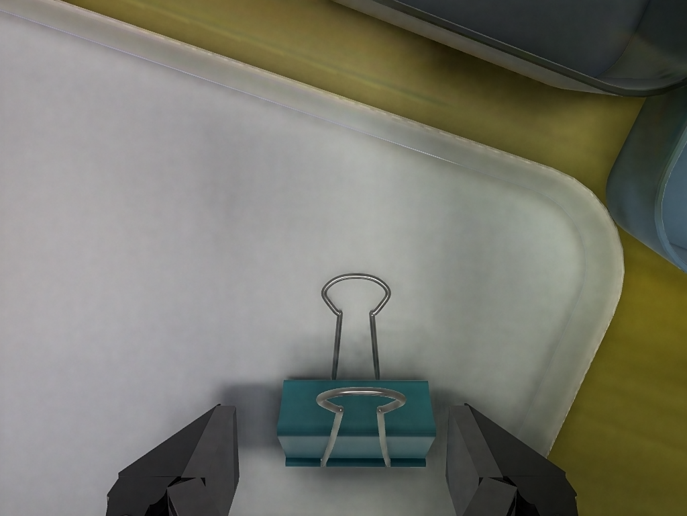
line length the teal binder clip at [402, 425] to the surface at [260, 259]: 7 cm.
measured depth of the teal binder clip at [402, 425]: 16 cm.
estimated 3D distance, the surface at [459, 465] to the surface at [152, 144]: 14 cm.
